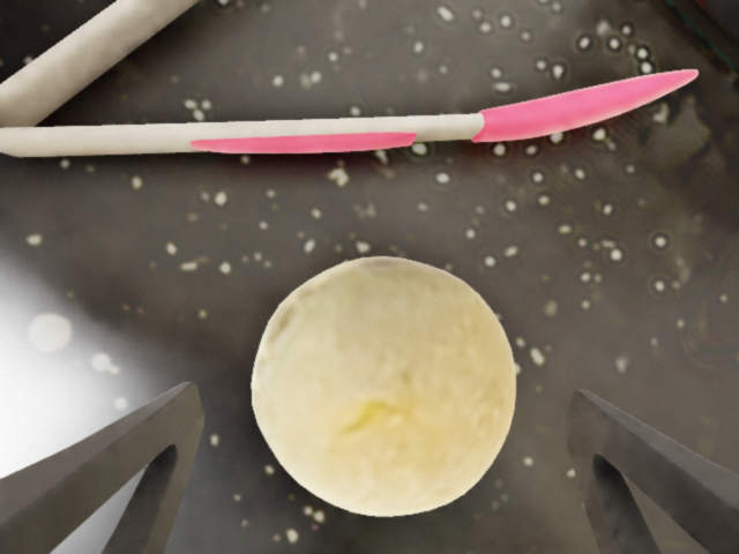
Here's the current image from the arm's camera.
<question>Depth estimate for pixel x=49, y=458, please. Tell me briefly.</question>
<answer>0.070 m or so.</answer>
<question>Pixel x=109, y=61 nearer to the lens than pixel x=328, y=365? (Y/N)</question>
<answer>N</answer>
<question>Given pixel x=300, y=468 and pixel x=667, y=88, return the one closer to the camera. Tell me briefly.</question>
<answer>Going with pixel x=300, y=468.</answer>
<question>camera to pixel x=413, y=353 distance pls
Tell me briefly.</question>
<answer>0.102 m, roughly.</answer>
